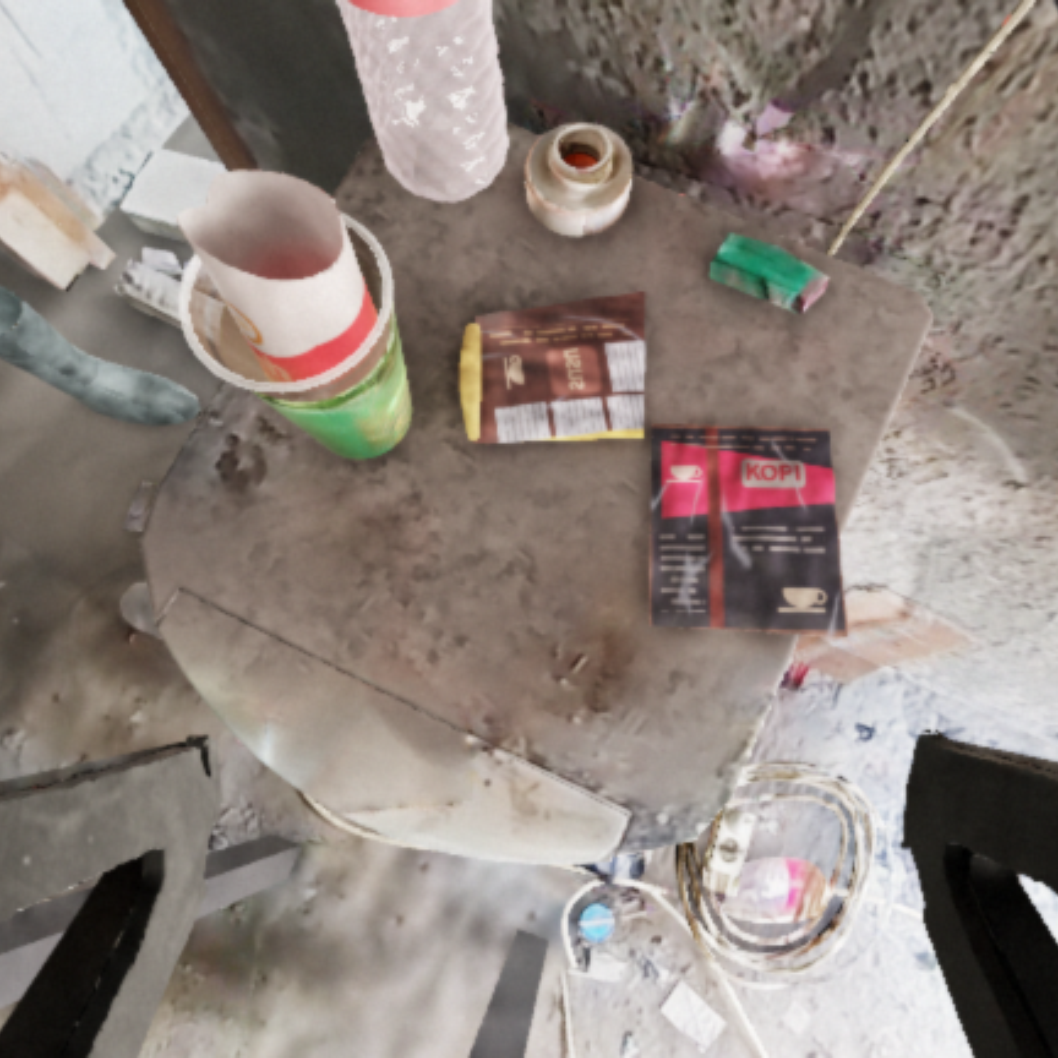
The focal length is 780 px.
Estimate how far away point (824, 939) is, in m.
1.268
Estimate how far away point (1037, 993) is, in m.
0.074
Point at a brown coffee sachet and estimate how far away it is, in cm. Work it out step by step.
Pixel: (584, 378)
Edges: (460, 371), (643, 365)
Apparent span = √((643 - 460)² + (371 - 365)²) = 183 px
Real span ≈ 8.9 cm
Distance from the camera = focal length · real span / apparent span = 780 · 8.9 / 183 = 37.9 cm
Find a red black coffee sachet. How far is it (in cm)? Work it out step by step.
Pixel: (750, 542)
Edges: (747, 631), (751, 426)
Apparent span = √((751 - 747)² + (631 - 426)²) = 205 px
Real span ≈ 9.9 cm
Distance from the camera = focal length · real span / apparent span = 780 · 9.9 / 205 = 37.7 cm
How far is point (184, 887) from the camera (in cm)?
8.7
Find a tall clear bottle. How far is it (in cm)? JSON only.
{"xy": [439, 52], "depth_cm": 31.0}
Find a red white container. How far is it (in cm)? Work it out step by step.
Pixel: (317, 300)
Edges: (225, 301), (346, 230)
Apparent span = √((346 - 225)² + (301 - 230)²) = 140 px
Real span ≈ 4.6 cm
Distance from the camera = focal length · real span / apparent span = 780 · 4.6 / 140 = 25.6 cm
